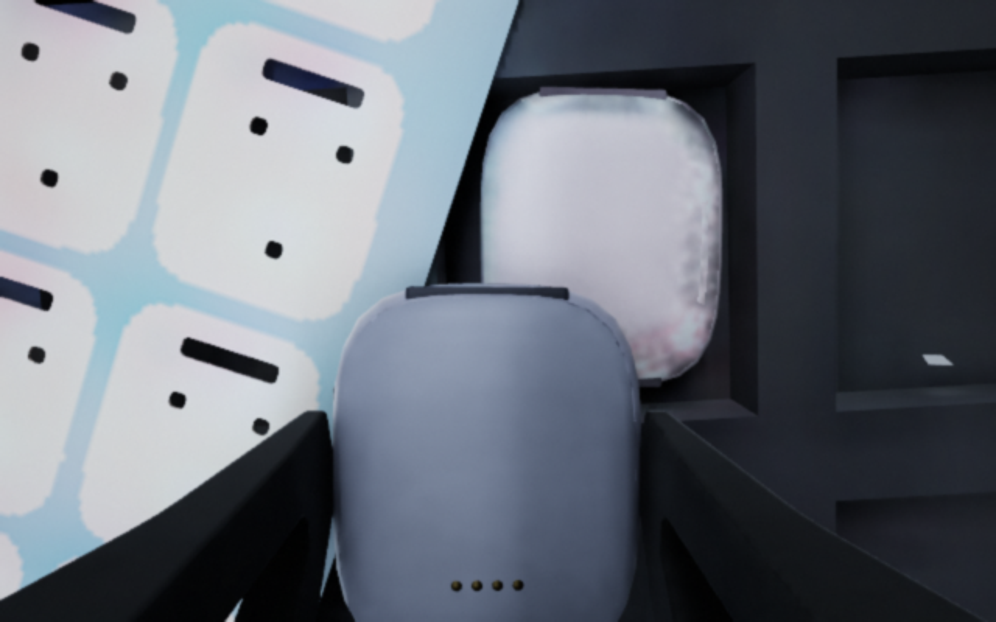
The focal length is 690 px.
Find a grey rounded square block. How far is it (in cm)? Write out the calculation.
Location: (483, 524)
Opposite edges: (336, 459), (634, 459)
Apparent span = 634 - 336 = 298 px
Real span ≈ 4.1 cm
Distance from the camera = focal length * real span / apparent span = 690 * 4.1 / 298 = 9.5 cm
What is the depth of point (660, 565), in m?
0.088
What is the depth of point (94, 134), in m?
0.116
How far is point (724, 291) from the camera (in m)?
0.138
